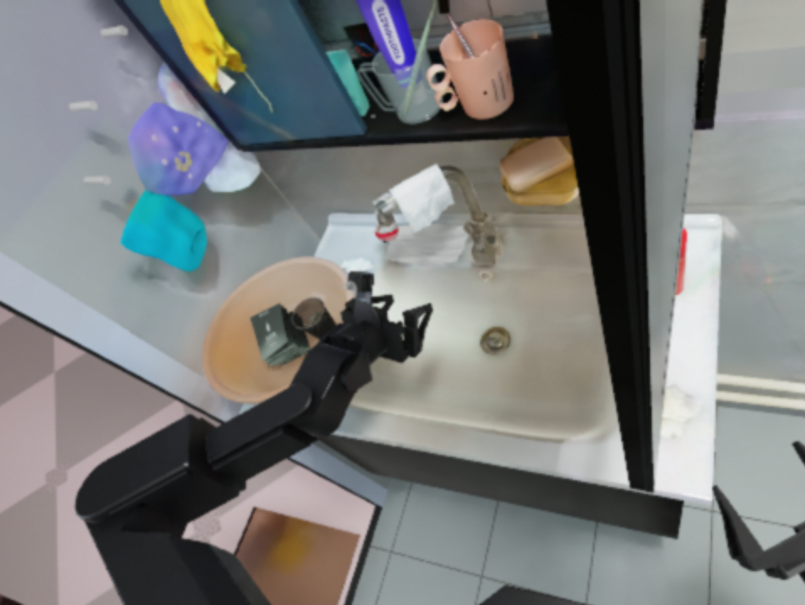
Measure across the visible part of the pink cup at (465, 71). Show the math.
Physical size: about 10.9 cm
Edges: (426, 79), (508, 64)
Apparent size = sqrt((508 - 426)^2 + (79 - 64)^2) = 83 px
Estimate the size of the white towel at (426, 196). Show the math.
Physical size: about 8.4 cm
Edges: (402, 210), (447, 185)
Apparent size = sqrt((447 - 402)^2 + (210 - 185)^2) = 51 px
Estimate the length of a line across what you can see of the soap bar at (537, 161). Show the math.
Physical size: about 10.3 cm
Edges: (505, 178), (565, 148)
Apparent size = sqrt((565 - 505)^2 + (178 - 148)^2) = 67 px
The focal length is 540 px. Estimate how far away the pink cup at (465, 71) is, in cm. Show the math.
Distance = focal length * physical size / apparent size = 540 * 10.9 / 83 = 70.9 cm
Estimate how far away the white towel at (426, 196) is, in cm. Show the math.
Distance = focal length * physical size / apparent size = 540 * 8.4 / 51 = 88.9 cm
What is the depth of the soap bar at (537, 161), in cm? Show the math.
Distance = focal length * physical size / apparent size = 540 * 10.3 / 67 = 83.0 cm
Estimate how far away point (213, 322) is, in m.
1.026
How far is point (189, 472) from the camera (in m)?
0.634
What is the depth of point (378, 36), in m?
0.724
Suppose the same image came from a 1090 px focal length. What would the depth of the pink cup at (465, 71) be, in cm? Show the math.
Distance = focal length * physical size / apparent size = 1090 * 10.9 / 83 = 143.1 cm
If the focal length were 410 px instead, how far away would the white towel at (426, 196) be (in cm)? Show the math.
Distance = focal length * physical size / apparent size = 410 * 8.4 / 51 = 67.5 cm
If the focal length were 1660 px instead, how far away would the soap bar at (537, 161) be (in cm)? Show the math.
Distance = focal length * physical size / apparent size = 1660 * 10.3 / 67 = 255.2 cm
